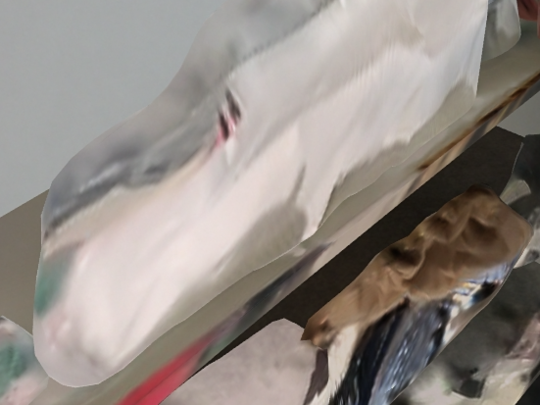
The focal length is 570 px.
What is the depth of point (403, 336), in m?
0.624
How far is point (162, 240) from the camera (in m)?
0.396
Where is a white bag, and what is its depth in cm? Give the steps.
Location: (208, 201)
Edges: (184, 58), (318, 228)
Size in the image = √((318 − 184)² + (228 − 58)²) = 216 px
True size ≈ 16.4 cm
Depth = focal length × true size ÷ size in the image = 570 × 16.4 ÷ 216 = 43.3 cm
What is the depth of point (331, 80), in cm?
43.8
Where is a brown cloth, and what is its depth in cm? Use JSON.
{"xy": [440, 255], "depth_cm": 64.2}
